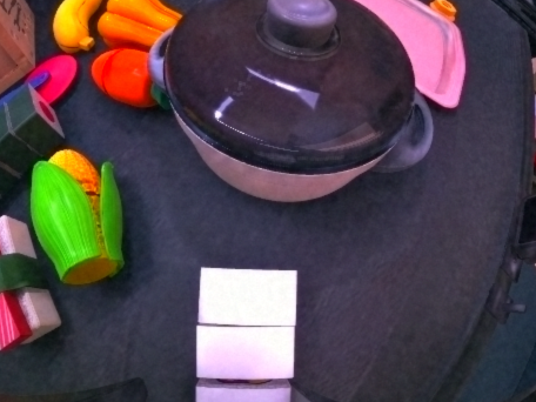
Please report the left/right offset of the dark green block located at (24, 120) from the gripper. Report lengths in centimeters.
That's 11.9cm left.
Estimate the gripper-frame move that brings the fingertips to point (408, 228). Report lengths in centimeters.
Move 10.8cm right, 4.6cm up and 6.1cm forward.
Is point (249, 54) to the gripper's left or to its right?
Going by the photo, right.
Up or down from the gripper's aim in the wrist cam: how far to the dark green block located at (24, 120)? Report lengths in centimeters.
Estimate: 11.0cm up.
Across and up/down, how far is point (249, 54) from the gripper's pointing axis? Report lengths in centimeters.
Go 1.3cm right and 12.7cm up.
